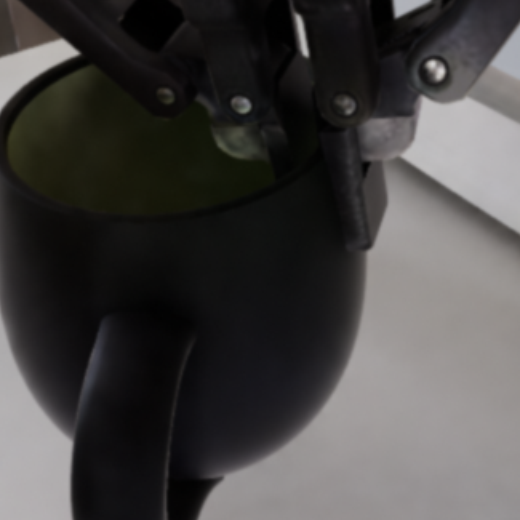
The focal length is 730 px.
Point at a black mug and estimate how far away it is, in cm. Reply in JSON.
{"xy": [210, 352], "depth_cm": 16.0}
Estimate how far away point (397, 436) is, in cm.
31.2
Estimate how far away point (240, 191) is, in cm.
25.1
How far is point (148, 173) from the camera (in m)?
0.250
